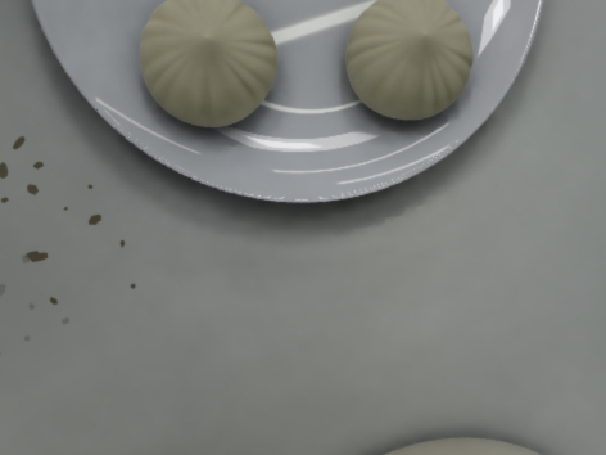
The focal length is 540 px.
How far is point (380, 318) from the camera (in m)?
0.360
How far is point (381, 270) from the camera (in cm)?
35.9
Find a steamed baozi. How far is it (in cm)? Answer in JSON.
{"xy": [213, 36], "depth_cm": 27.8}
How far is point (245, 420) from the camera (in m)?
0.349
